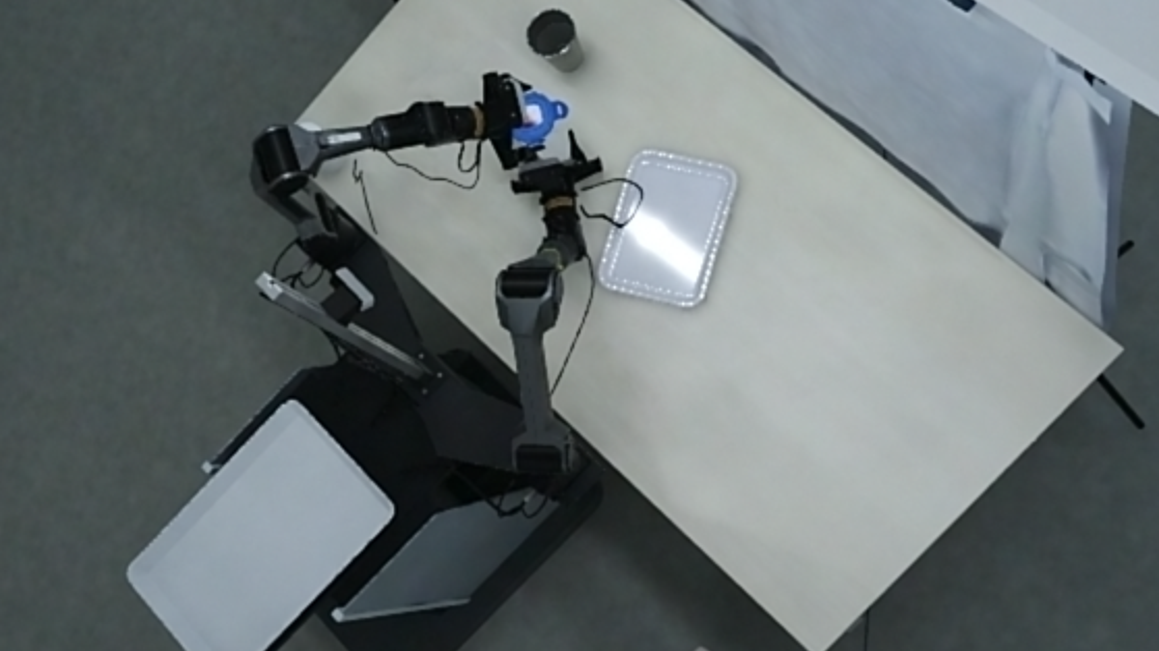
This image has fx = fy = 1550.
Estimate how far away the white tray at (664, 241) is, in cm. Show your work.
Actual size ~ 25.6 cm
Opposite edges: (646, 298), (688, 158)
Size in pixels = sqrt((688 - 646)**2 + (298 - 158)**2) = 146 px
Depth = focal length * actual size / size in pixels = 1550 * 25.6 / 146 = 271.8 cm
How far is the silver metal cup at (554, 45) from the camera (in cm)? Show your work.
Actual size ~ 11.8 cm
Opposite edges: (542, 10), (564, 72)
Size in pixels = sqrt((564 - 542)**2 + (72 - 10)**2) = 66 px
Depth = focal length * actual size / size in pixels = 1550 * 11.8 / 66 = 277.1 cm
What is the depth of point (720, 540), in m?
2.592
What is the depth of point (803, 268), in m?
2.611
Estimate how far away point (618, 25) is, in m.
2.783
